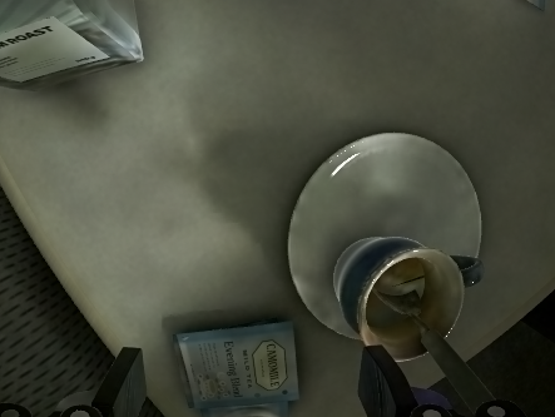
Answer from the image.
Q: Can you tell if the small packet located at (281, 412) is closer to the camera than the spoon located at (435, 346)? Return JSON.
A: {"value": false}
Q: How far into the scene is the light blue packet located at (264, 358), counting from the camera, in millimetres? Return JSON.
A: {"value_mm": 259}
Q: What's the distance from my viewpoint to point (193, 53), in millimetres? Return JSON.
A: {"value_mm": 237}
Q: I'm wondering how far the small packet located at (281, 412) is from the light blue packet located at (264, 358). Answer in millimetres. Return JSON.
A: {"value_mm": 51}
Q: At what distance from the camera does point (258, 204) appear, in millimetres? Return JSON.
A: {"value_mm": 257}
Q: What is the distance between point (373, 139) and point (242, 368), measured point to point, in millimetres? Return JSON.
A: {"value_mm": 174}
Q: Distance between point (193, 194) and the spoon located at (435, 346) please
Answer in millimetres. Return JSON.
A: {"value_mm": 170}
